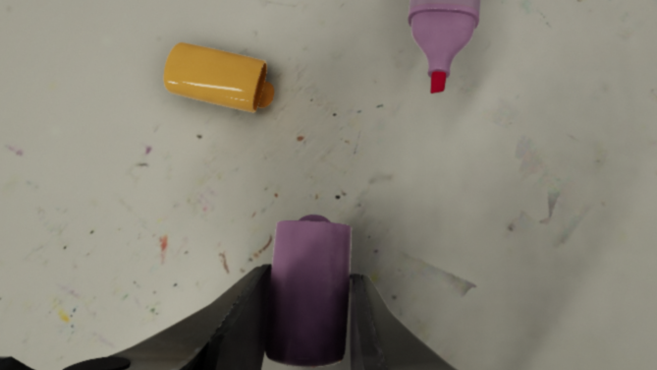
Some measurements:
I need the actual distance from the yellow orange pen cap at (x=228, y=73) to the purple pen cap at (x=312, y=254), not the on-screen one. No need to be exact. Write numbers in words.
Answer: ten centimetres
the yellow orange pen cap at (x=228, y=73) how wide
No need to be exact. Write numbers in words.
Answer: two centimetres
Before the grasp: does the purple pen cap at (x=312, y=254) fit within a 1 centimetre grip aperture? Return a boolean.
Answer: false
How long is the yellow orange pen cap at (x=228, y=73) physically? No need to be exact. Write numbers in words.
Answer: five centimetres
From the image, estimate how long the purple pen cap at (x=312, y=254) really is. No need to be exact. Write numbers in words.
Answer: five centimetres
